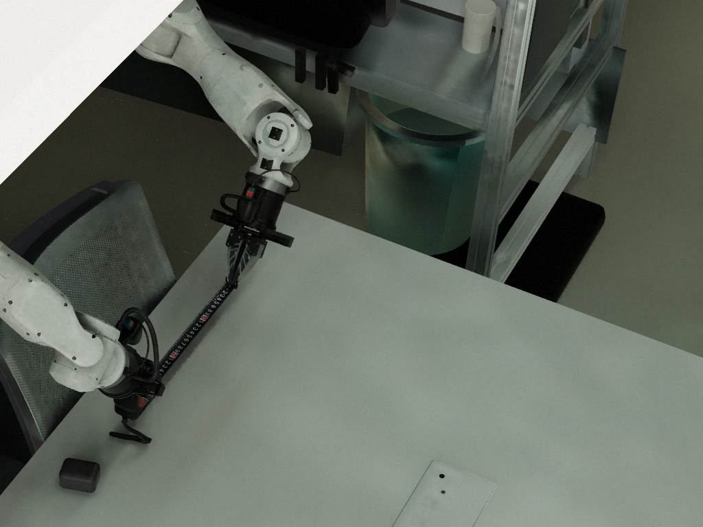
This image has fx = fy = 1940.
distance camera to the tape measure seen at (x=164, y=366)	3.14 m
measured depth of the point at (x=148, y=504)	3.06 m
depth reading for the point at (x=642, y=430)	3.26 m
